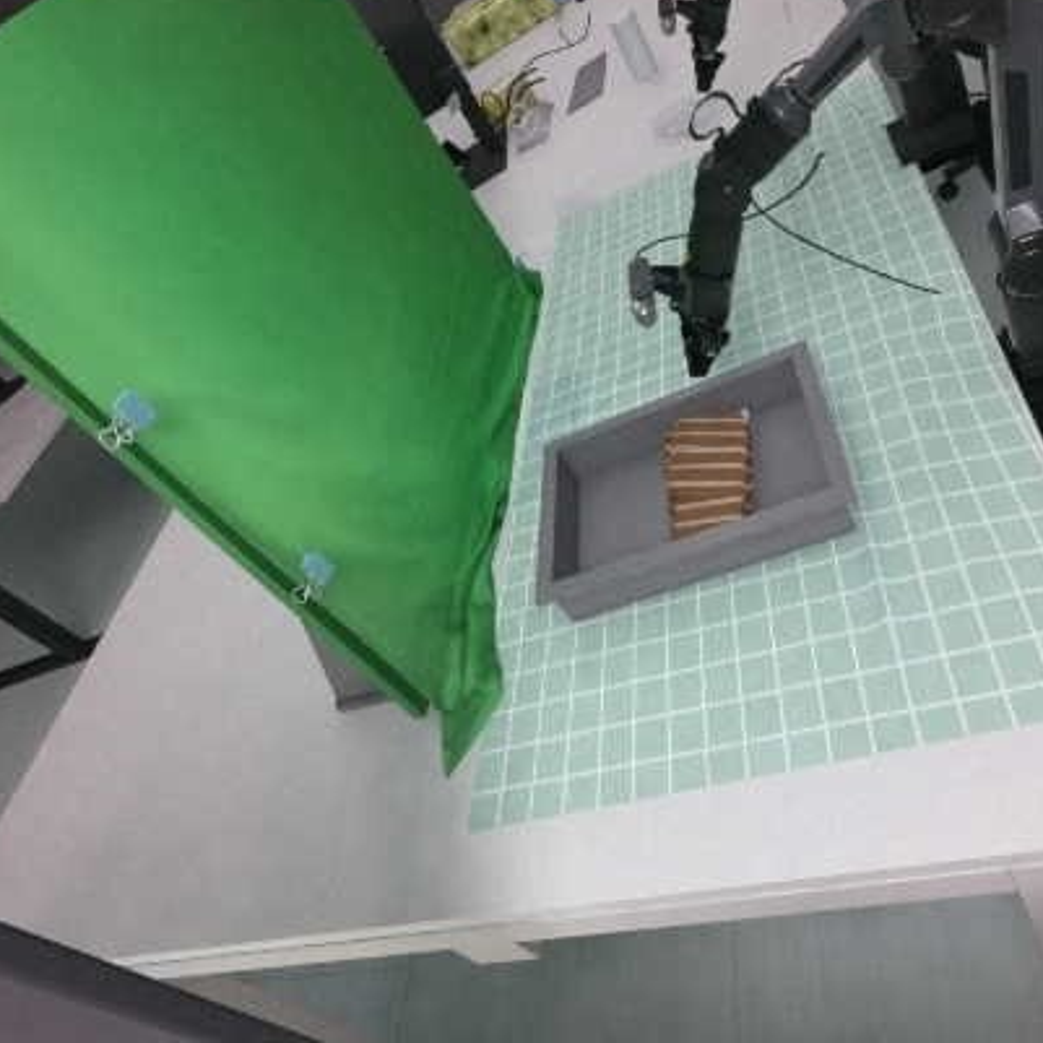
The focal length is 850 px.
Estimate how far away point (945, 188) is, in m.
2.463
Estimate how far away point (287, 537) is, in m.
0.857
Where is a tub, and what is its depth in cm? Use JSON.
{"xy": [586, 513], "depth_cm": 113.5}
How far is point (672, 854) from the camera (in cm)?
77.1
